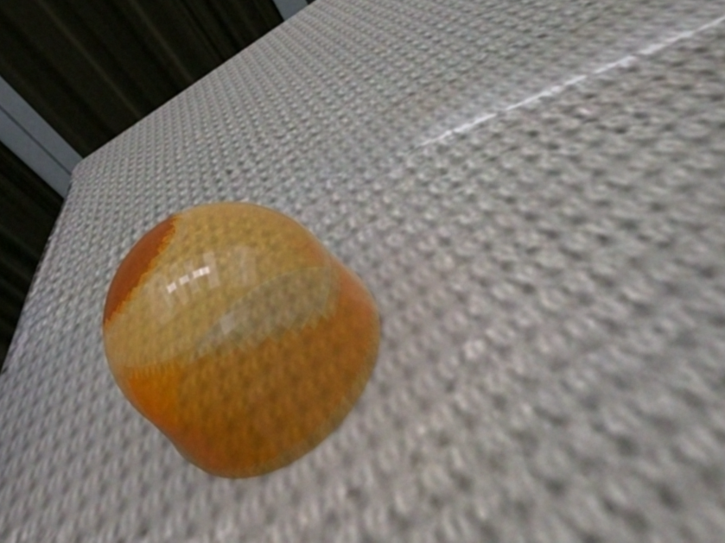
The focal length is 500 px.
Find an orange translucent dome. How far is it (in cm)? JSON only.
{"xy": [238, 360], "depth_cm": 11.8}
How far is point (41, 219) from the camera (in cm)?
63.1
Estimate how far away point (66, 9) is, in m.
0.72
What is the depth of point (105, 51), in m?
0.76
